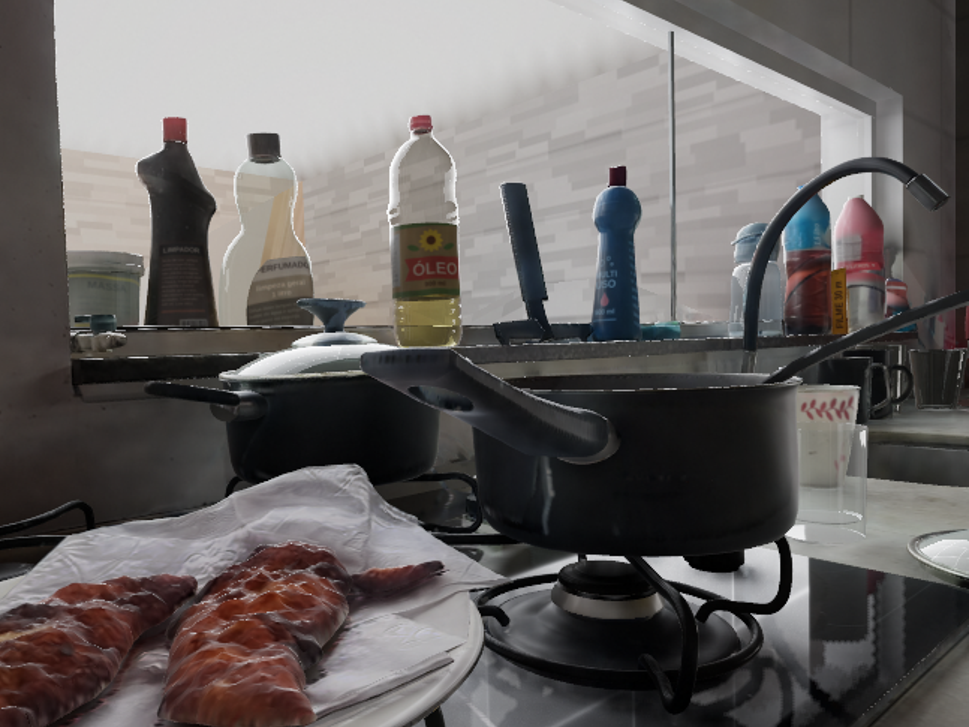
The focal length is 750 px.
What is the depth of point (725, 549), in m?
0.328
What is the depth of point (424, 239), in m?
0.811
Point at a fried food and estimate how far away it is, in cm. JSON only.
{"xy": [304, 603], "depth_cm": 22.7}
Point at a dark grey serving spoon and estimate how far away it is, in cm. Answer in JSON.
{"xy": [956, 303], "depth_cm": 29.6}
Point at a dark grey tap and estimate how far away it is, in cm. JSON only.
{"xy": [939, 195], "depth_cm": 86.3}
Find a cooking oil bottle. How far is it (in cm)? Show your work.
Position in the image: (429, 294)
Edge pixels: (389, 239), (457, 236)
Size in the image = sqrt((457 - 389)**2 + (239 - 236)**2) = 68 px
Actual size ~ 7.6 cm
Depth = focal length * actual size / size in the image = 750 * 7.6 / 68 = 83.8 cm
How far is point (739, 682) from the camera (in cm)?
33.6
